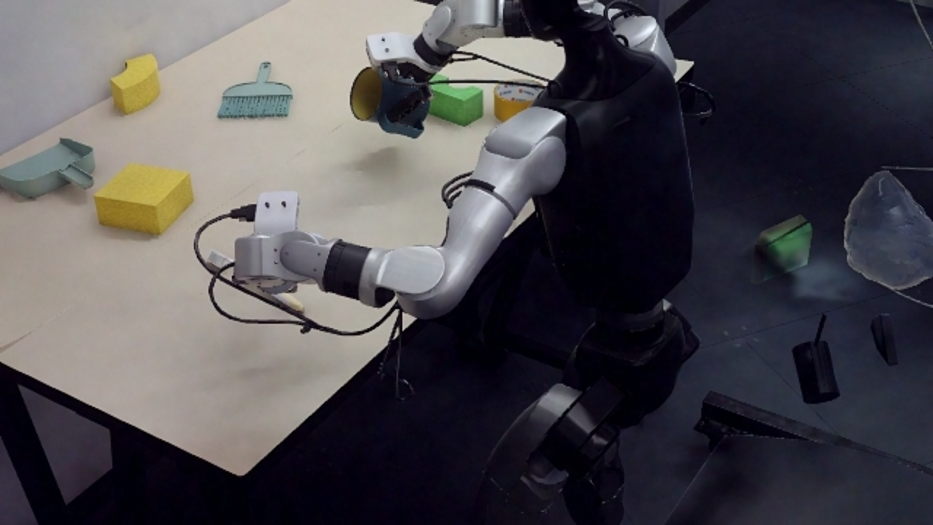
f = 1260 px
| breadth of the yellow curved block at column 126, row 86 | 0.08 m |
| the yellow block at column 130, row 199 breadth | 0.13 m |
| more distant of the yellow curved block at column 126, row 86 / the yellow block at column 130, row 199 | the yellow curved block |
